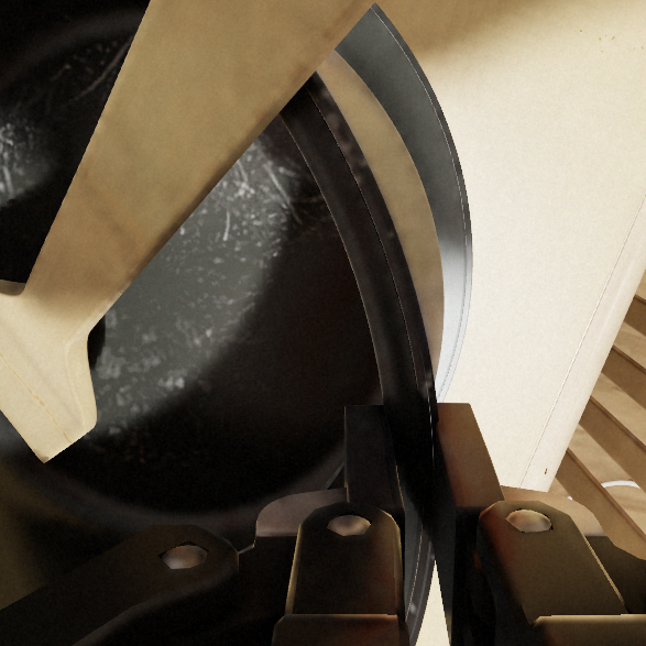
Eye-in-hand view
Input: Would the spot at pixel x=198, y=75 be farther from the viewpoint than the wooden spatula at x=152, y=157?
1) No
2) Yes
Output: 1)
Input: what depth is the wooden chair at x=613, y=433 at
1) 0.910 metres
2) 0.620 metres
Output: 2)
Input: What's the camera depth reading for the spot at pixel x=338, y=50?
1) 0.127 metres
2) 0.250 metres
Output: 2)
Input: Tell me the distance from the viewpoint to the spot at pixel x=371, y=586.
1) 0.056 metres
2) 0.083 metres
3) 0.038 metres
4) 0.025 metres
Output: 2)
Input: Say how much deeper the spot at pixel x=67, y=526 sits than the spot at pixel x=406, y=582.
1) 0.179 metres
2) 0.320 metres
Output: 1)
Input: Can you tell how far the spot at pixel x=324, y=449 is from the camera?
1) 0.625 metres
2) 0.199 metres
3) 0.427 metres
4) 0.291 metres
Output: 4)
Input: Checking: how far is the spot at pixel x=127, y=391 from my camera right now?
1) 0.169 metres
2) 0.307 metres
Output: 2)
